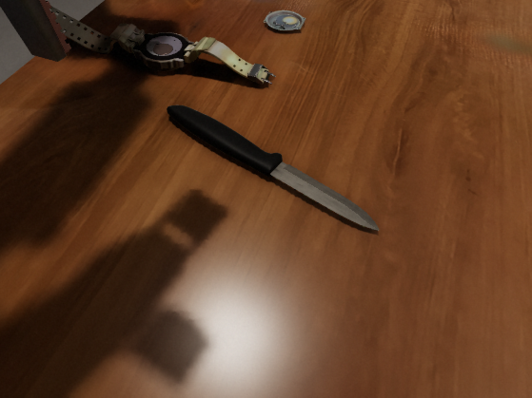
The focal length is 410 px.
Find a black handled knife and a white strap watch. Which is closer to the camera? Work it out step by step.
Black handled knife: pixel (230, 140), depth ≈ 33.0 cm
White strap watch: pixel (159, 57), depth ≈ 39.6 cm
Depths: 33.0 < 39.6
Closer to the camera: black handled knife
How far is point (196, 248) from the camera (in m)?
0.278
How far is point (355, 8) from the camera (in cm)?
49.4
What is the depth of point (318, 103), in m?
0.379
